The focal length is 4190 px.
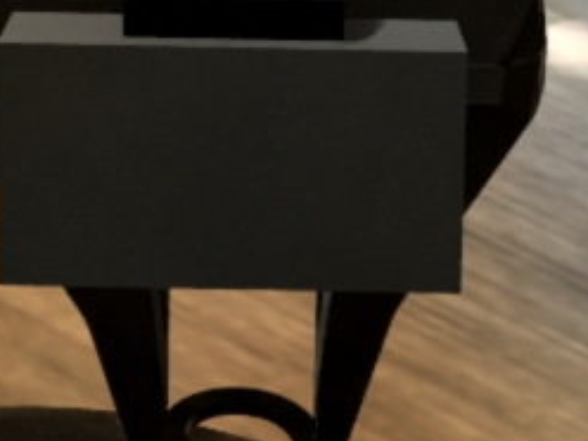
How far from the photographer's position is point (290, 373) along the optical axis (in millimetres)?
669

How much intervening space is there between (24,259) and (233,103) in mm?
24

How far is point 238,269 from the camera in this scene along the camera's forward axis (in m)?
0.378

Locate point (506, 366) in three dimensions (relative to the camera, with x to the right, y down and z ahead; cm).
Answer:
(3.4, 2.3, 67.3)

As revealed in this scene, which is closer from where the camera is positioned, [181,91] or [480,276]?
[181,91]

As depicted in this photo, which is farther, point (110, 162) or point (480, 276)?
point (480, 276)

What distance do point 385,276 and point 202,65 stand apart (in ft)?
0.083

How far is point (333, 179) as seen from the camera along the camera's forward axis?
376 mm

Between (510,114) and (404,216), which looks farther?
(510,114)

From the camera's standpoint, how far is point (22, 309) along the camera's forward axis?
0.681 m

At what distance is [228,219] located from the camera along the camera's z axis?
37.7cm

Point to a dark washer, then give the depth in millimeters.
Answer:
(292, 416), 518 millimeters

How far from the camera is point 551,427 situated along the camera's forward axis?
25.96 inches

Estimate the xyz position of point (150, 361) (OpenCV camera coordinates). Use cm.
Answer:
(-1.7, 1.6, 48.8)

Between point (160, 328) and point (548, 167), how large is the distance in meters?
0.240

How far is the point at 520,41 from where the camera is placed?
44.8 centimetres

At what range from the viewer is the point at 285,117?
37.5 cm
